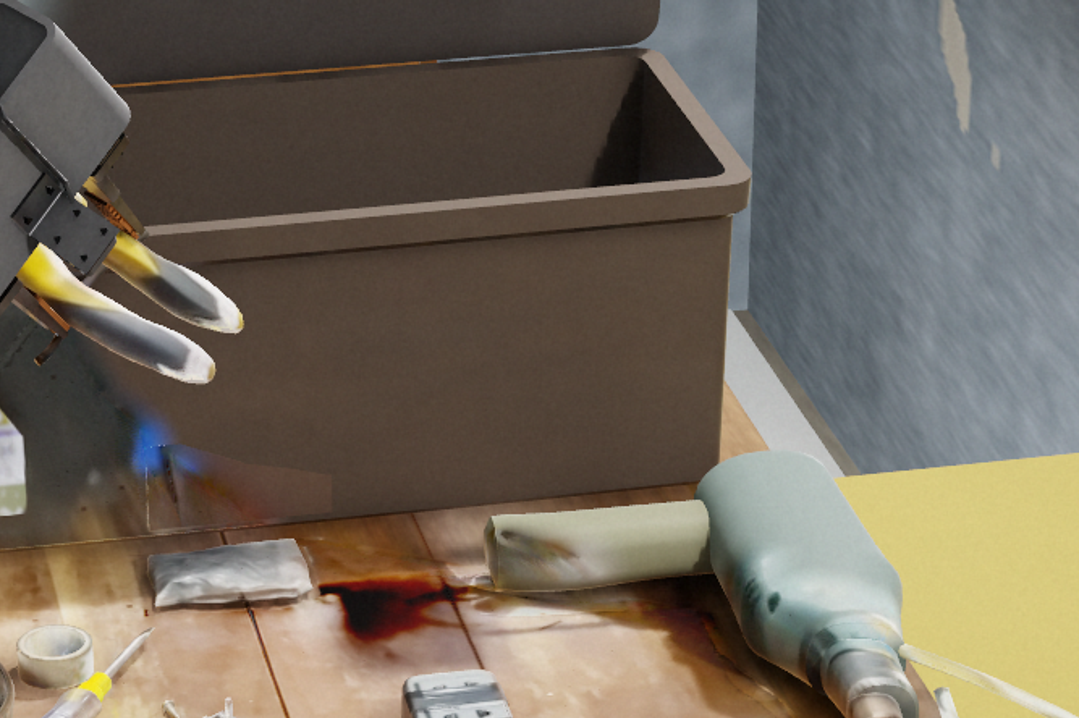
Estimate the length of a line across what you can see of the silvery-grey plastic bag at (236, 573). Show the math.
Actual size ≈ 8.6 cm
Opposite edges: (150, 581), (307, 567)
Size in the image = √((307 - 150)² + (581 - 567)²) = 158 px
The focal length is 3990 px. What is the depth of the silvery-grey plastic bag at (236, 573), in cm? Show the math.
Depth = focal length · actual size / size in the image = 3990 · 8.6 / 158 = 217.2 cm
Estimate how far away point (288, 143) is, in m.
2.37
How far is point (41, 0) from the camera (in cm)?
229.3
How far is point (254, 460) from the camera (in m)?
2.23
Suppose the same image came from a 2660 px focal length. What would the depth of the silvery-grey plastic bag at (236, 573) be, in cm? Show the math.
Depth = focal length · actual size / size in the image = 2660 · 8.6 / 158 = 144.8 cm
